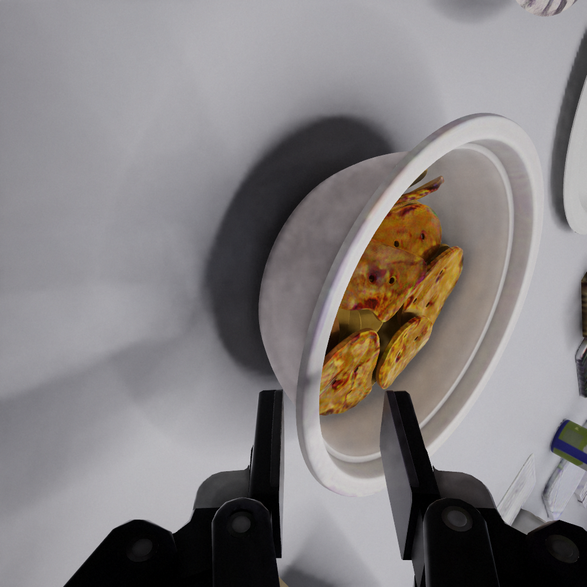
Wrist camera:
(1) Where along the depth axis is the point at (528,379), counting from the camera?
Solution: 20.7 in
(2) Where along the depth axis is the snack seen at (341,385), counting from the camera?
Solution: 8.4 in
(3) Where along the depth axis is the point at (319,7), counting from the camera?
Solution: 7.2 in
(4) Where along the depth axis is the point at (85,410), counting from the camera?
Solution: 6.9 in
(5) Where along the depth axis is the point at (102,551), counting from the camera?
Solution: 3.8 in
